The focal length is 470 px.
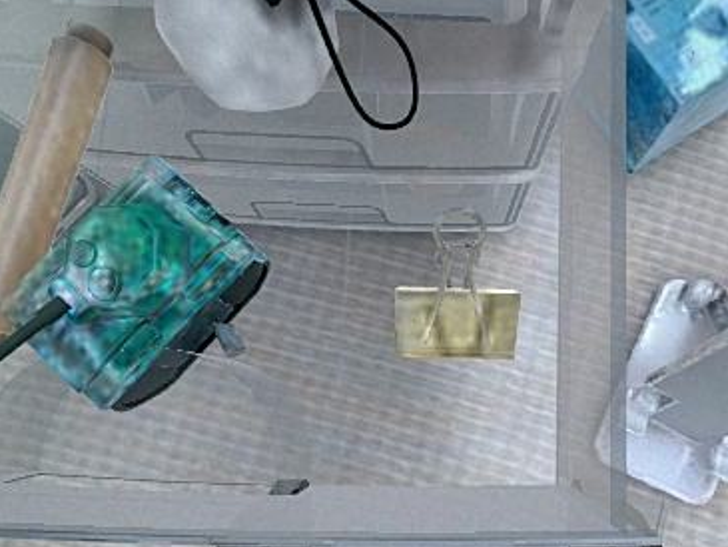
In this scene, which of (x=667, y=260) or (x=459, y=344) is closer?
(x=459, y=344)

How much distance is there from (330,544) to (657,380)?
17.6 centimetres

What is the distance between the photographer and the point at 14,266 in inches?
5.35

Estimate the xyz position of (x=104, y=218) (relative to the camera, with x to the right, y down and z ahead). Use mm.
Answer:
(-52, -9, 114)

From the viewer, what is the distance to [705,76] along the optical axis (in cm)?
20.4

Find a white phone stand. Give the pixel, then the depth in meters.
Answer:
(695, 356), 0.157 meters

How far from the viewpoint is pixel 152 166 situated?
0.127 metres

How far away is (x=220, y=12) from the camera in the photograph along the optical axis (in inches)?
4.62

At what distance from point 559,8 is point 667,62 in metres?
0.117

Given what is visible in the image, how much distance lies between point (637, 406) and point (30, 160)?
0.242m

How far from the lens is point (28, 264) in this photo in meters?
0.138

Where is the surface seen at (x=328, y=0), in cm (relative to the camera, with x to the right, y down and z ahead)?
(-0.6, -6.3, 12.9)

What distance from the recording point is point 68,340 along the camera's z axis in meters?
0.114

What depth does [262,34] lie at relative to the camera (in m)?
0.119

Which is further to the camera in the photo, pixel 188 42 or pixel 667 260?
pixel 667 260

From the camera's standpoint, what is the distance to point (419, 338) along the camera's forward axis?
11.9 centimetres

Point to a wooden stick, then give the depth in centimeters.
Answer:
[60,86], 14.5 centimeters

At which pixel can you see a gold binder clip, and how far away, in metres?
(453, 318), 0.116 metres

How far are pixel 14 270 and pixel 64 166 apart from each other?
0.030 m
